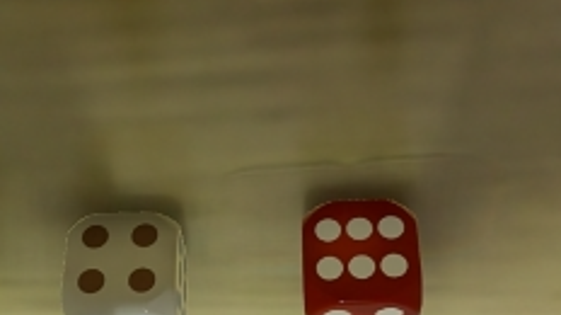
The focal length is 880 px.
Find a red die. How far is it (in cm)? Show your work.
Location: (380, 296)
Edge pixels: (302, 272), (423, 272)
Apparent size = 423 - 302 = 121 px
True size ≈ 1.4 cm
Depth = focal length * true size / apparent size = 880 * 1.4 / 121 = 10.2 cm
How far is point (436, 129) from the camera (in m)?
0.094
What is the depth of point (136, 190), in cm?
10.5
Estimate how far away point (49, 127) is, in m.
0.094
